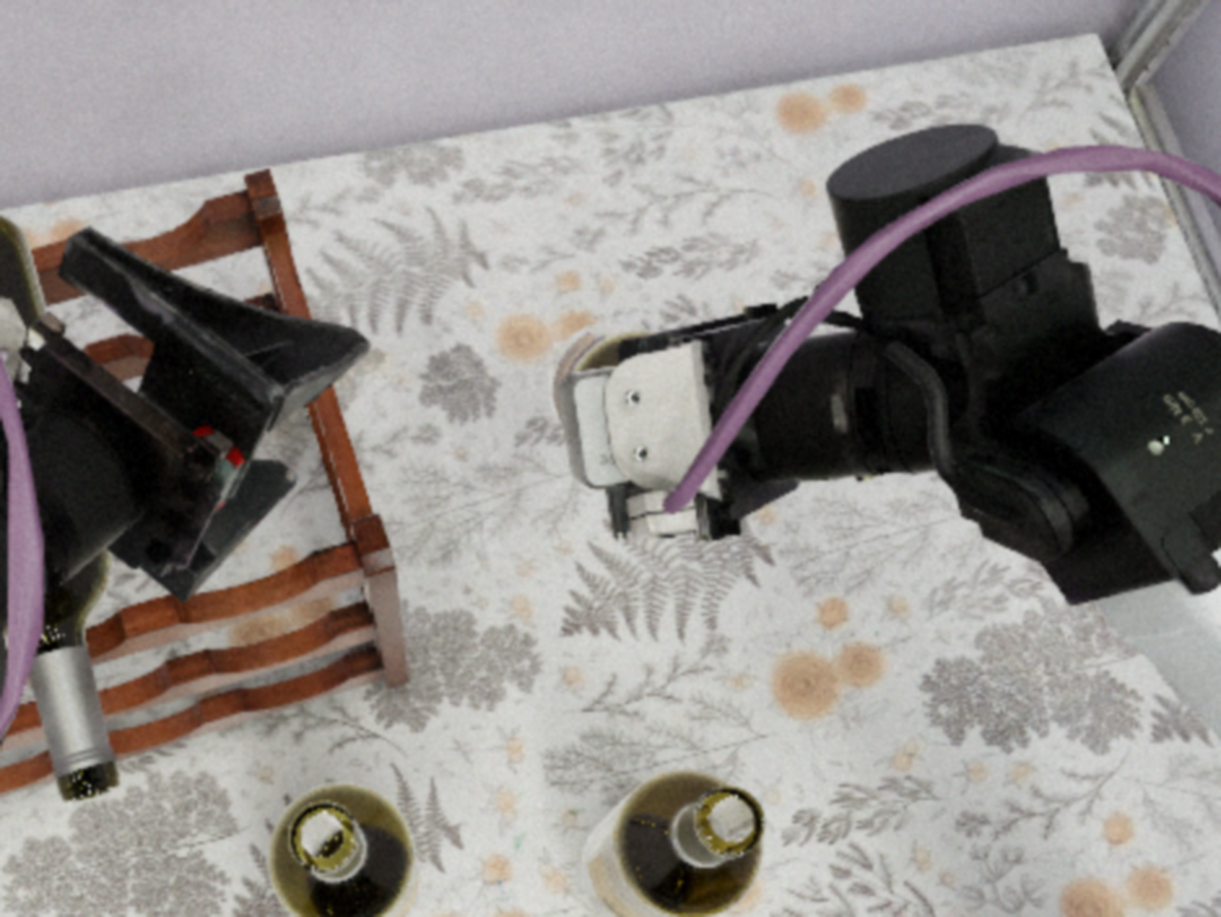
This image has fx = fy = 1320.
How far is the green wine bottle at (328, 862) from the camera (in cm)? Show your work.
Actual size: about 7.5 cm
Opposite edges: (267, 862), (417, 862)
Apparent size = 417 - 267 = 150 px
Depth = focal length * actual size / apparent size = 1320 * 7.5 / 150 = 66.0 cm
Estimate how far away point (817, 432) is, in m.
0.501
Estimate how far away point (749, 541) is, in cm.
91.8
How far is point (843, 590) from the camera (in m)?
0.906
